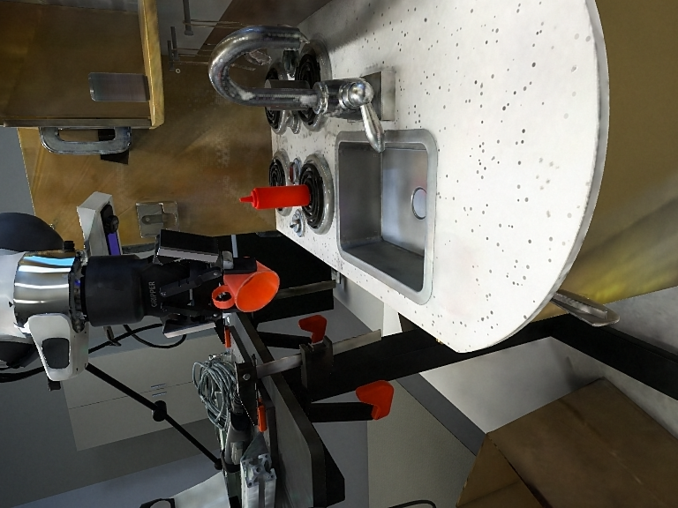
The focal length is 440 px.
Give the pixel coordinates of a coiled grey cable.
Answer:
(226, 381)

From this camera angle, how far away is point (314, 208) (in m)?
0.711

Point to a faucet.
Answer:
(276, 37)

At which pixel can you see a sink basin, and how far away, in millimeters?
(392, 177), 634 millimeters

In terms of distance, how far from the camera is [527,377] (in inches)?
43.53

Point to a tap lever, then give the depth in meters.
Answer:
(361, 89), 0.449 meters

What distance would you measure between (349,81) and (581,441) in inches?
28.37

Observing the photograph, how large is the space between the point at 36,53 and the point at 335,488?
24.76 inches

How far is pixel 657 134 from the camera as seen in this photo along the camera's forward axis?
528 millimetres

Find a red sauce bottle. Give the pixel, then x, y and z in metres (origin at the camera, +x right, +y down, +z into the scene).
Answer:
[279, 200], at (-0.094, -0.085, 0.694)

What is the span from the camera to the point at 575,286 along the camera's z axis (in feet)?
1.753

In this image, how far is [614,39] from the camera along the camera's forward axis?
1.523ft

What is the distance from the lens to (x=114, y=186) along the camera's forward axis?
2.805 ft

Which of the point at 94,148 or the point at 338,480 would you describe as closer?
the point at 338,480

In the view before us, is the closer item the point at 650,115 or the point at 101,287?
the point at 101,287

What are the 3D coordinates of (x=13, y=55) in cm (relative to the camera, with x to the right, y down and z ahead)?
(-37.4, -22.9, 50.4)

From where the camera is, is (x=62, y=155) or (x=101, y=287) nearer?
(x=101, y=287)

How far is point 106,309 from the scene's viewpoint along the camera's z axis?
433mm

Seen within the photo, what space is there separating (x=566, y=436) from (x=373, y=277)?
49.9 centimetres

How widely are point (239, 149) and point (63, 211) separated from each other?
35.7 centimetres

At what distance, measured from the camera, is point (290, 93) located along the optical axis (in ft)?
1.538

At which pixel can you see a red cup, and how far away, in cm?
[255, 283], 53.5 cm

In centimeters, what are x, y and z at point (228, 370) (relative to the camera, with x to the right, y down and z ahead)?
(-19.4, 20.5, 76.9)
